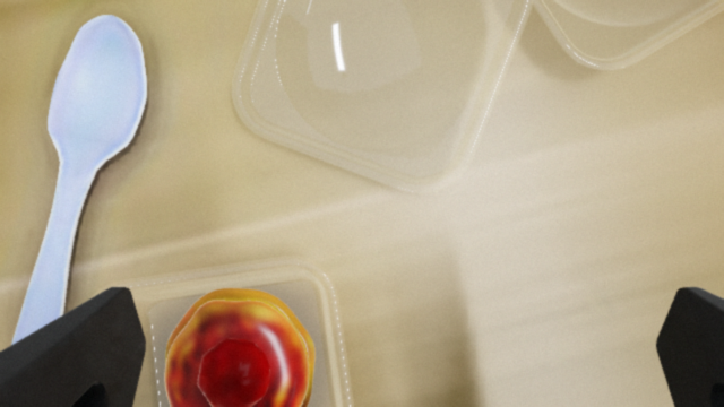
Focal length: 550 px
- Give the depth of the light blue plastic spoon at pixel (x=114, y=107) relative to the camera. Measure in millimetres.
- roughly 178 millimeters
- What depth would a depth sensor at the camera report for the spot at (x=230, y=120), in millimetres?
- roughly 182 millimeters
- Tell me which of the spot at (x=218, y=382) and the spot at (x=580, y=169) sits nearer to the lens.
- the spot at (x=218, y=382)
